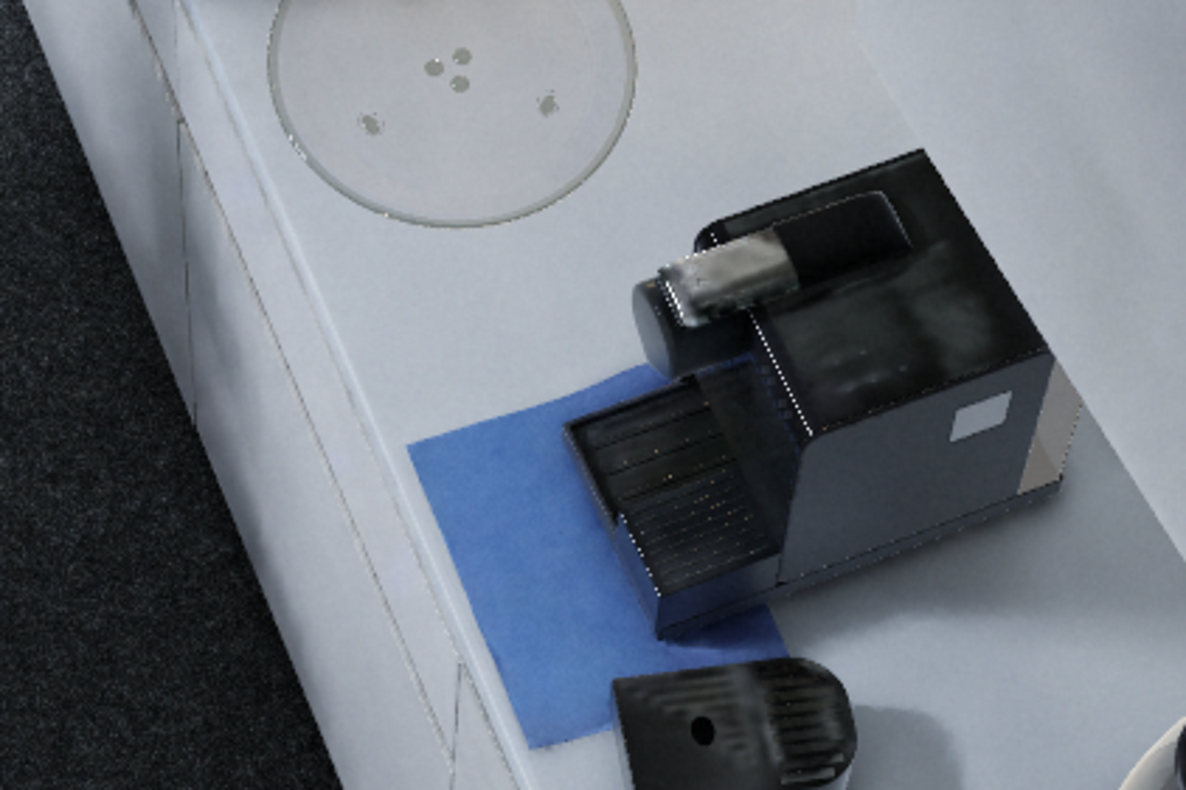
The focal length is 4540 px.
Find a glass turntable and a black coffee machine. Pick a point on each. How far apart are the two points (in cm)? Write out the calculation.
Glass turntable: pixel (487, 74), depth ~ 330.9 cm
Black coffee machine: pixel (754, 484), depth ~ 306.9 cm
Difference in the image plane ~ 34.6 cm
Depth difference = 330.9 - 306.9 = 24.0 cm
Distance = sqrt(difference in the image plane**2 + depth difference**2) = sqrt(34.6**2 + 24.0**2) = 42.1 cm
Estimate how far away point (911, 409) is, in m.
2.95
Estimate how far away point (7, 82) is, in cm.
434.4
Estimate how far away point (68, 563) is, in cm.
409.7
